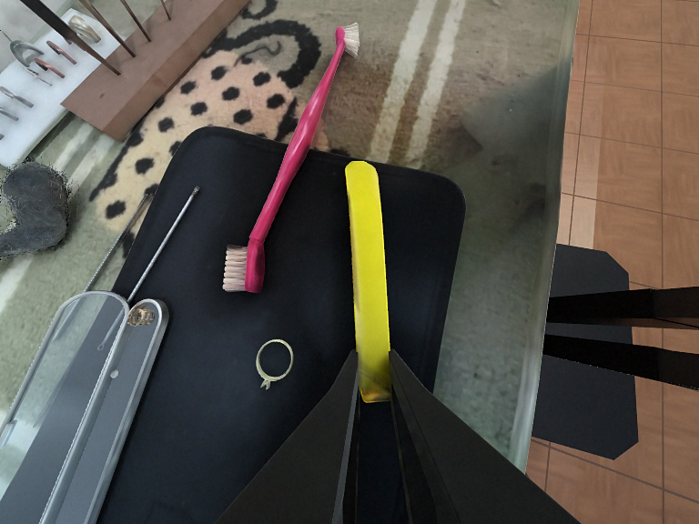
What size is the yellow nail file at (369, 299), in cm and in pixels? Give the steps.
Real size ≈ 12.8 cm
Endpoints: (361, 161), (376, 402)
Size in pixels = √((376 - 361)² + (402 - 161)²) = 241 px
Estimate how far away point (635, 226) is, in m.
0.95
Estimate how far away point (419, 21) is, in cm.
19.0
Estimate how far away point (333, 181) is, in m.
0.15
